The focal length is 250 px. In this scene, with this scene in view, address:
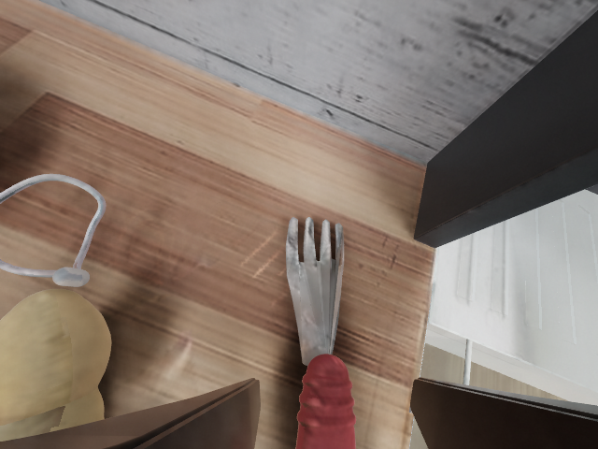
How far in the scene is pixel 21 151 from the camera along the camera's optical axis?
0.11 metres

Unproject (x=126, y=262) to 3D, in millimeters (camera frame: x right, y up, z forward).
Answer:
(-68, -15, 98)

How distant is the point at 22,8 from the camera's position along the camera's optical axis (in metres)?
0.13

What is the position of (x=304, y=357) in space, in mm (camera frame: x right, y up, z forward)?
(2, -48, 89)

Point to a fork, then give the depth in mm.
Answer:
[325, 417], 77 mm

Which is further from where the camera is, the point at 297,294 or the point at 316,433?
the point at 297,294

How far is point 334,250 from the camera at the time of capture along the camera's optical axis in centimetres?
11.5

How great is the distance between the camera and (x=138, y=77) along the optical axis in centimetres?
13.1

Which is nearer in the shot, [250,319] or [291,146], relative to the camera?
[250,319]

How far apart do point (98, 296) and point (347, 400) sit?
0.10 meters

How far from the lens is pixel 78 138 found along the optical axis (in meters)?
0.11

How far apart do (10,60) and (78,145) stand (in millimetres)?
61

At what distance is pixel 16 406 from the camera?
0.06 meters

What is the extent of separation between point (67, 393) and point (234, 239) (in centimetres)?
6.5

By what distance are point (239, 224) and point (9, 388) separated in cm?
7.7

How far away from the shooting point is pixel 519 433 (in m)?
0.04

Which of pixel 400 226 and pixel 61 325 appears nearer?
pixel 61 325

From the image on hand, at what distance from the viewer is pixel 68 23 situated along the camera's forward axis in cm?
13.5
